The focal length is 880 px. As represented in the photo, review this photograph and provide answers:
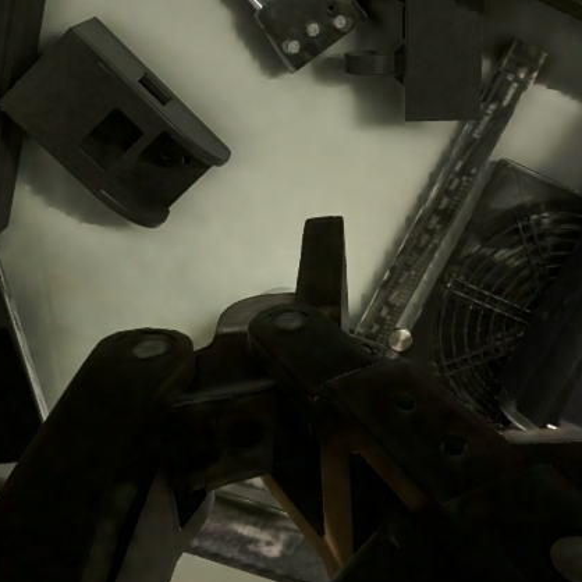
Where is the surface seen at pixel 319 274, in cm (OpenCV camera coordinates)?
(0.5, -0.3, 14.0)

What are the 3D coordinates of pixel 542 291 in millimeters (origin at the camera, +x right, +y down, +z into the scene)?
(122, 0, 421)

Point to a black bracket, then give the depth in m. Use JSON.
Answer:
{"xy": [446, 0], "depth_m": 0.345}

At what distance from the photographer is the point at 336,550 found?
4.32 inches

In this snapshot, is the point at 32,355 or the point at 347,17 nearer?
the point at 347,17

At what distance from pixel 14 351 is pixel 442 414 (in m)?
0.34

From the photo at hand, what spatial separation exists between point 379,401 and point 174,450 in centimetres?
3.4

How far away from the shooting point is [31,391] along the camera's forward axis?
1.367 feet

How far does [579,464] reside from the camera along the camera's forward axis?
0.09 m

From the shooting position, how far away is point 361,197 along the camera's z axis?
40.8 centimetres

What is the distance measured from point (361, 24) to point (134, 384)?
30.2 cm

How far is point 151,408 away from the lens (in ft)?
0.35

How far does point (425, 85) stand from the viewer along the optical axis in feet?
1.17

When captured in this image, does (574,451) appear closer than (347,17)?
Yes

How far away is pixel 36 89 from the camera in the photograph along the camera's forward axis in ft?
1.13

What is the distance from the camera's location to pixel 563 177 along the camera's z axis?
1.324 feet

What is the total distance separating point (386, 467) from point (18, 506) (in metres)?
0.04

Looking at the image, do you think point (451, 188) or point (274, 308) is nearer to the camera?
point (274, 308)
